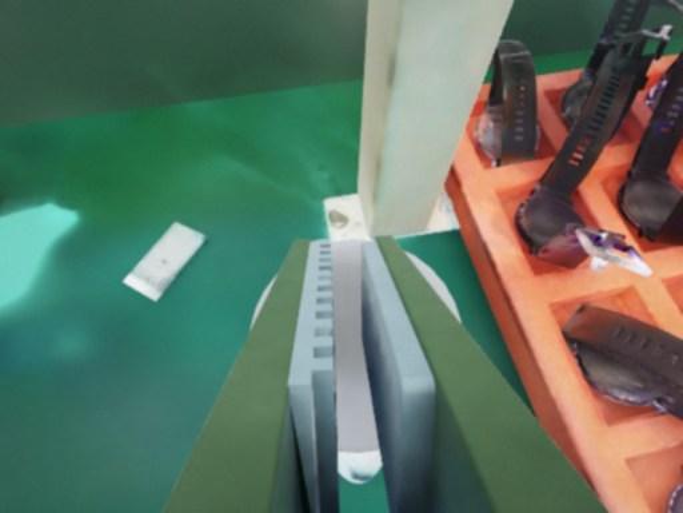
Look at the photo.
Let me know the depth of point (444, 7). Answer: 12.2 centimeters
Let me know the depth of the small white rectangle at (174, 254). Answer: 24.8 centimeters
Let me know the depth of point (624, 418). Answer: 19.6 centimeters
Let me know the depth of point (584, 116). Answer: 22.5 centimeters
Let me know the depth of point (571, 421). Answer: 18.2 centimeters
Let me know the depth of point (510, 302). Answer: 21.0 centimeters
